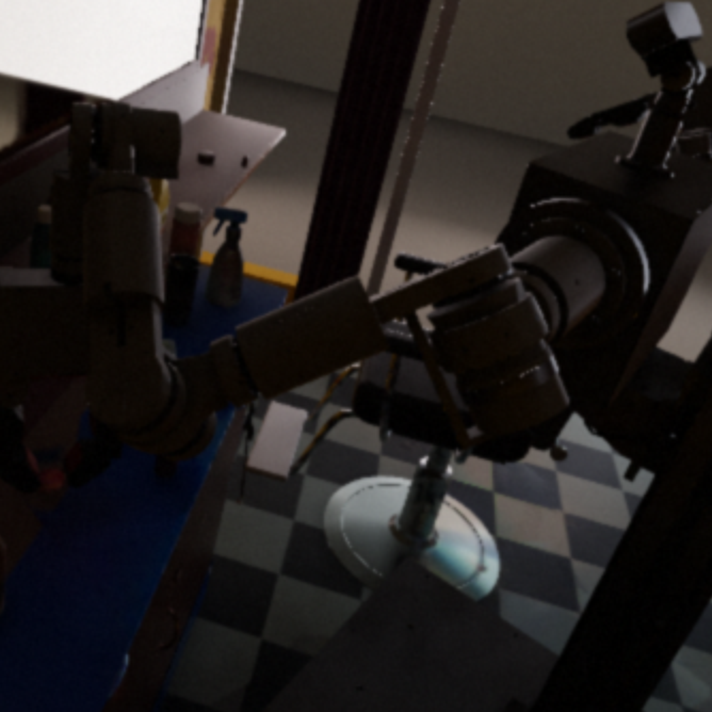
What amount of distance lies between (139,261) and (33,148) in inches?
37.50

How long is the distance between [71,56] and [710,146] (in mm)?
1204

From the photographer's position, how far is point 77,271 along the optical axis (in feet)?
2.696

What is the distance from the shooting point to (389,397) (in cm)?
191.3

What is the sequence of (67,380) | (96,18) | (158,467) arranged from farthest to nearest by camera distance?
(96,18) > (67,380) > (158,467)

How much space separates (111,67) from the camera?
1788 mm

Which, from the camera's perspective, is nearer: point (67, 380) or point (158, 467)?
point (158, 467)

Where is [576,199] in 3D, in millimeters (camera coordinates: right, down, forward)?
(231, -169, 872)

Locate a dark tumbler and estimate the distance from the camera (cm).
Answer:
(173, 314), 140.9 cm

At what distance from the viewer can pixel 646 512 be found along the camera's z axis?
108.1 cm

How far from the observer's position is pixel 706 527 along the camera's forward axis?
3.540 feet

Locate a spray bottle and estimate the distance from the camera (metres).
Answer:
(229, 254), 1.484 metres

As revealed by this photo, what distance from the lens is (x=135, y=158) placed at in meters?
0.766

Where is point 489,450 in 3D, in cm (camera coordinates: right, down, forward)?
(31.4, 22.4, 199.7)

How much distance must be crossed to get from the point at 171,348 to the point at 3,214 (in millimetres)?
446

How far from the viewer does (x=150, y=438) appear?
70.1cm

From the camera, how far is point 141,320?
27.24 inches

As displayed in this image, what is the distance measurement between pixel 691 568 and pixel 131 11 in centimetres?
161.7

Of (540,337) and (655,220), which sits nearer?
(540,337)
